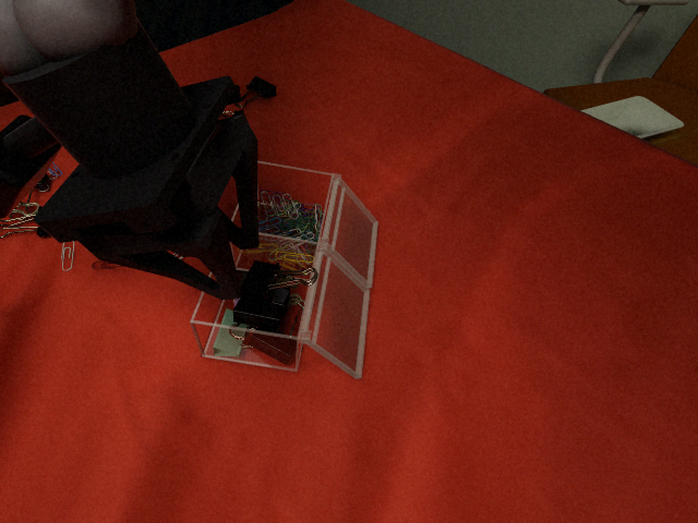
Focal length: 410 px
Of the spot at pixel (249, 192) and the spot at pixel (61, 37), the one in front from the camera's view is the spot at pixel (61, 37).
Looking through the camera, the black binder clip at (263, 314) is about 28.0 centimeters away.
The spot at pixel (534, 130) is at a depth of 53.0 centimeters.
Seen from the camera, the spot at pixel (566, 520) lies at a depth of 25.7 centimeters.
Relative to the camera, the spot at pixel (525, 202) sits at a depth of 44.1 centimeters.
The spot at pixel (622, 337) has a depth from the camera of 34.8 centimeters.
The z-distance from the camera to the spot at pixel (633, 148) is 53.2 centimeters.
